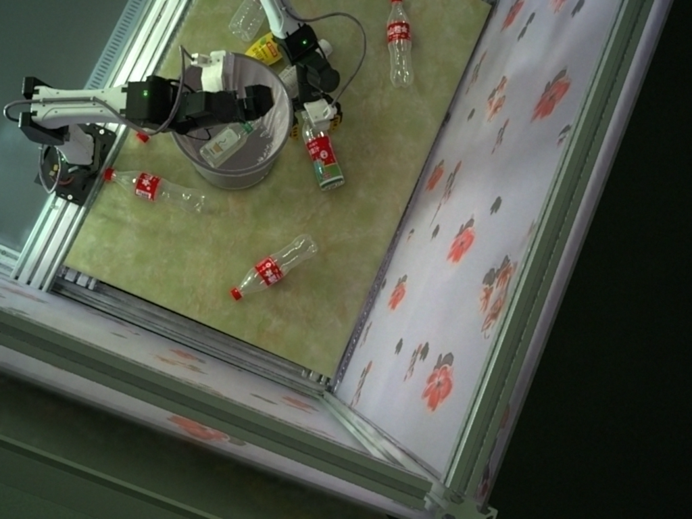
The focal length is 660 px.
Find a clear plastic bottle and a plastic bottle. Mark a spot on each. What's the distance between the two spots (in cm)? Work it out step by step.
Clear plastic bottle: at (274, 267), depth ≈ 160.1 cm
Plastic bottle: at (328, 165), depth ≈ 164.5 cm
Offset in the image plane ≈ 28.4 cm
Depth offset = 164.5 - 160.1 = 4.4 cm
Total distance = √(offset in the image plane² + depth offset²) = √(28.4² + 4.4²) = 28.7 cm
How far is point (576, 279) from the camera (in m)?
2.616
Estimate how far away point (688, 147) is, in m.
2.747
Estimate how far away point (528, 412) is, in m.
2.535
